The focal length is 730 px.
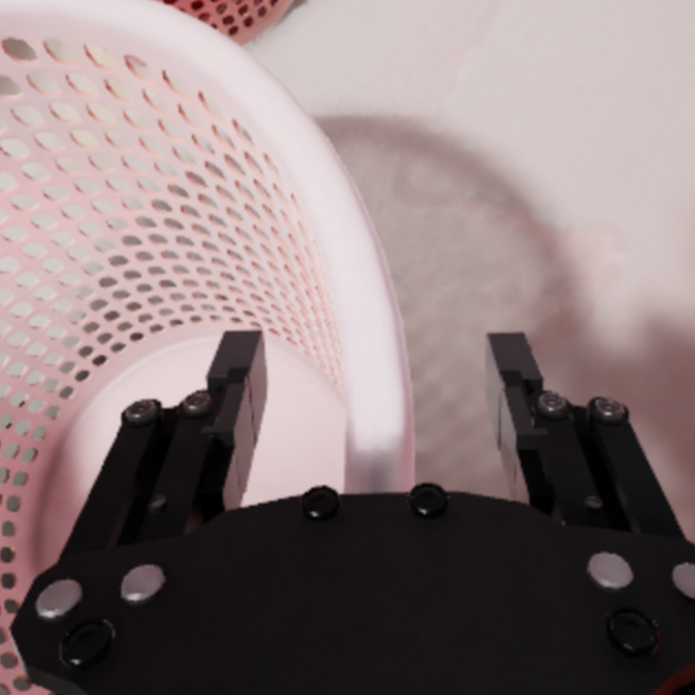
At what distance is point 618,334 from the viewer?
0.418 m

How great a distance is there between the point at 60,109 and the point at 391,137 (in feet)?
0.861

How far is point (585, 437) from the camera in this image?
137 millimetres

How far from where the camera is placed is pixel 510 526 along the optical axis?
11.0cm

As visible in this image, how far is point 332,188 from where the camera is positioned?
0.183 m

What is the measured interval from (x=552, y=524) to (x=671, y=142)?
1.318 feet

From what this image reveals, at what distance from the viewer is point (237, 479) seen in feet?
0.450

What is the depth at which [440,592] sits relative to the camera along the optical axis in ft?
0.333

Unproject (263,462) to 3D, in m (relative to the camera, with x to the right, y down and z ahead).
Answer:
(-0.046, 0.058, 0.439)

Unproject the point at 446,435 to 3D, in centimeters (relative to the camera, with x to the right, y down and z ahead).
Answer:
(5.6, 4.3, 42.5)

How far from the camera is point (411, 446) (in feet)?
0.565

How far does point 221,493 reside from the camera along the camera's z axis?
0.412ft

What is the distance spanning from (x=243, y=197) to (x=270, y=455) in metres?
0.199

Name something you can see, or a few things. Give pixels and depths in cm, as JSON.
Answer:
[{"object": "pink basket", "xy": [360, 448], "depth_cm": 16.7}]
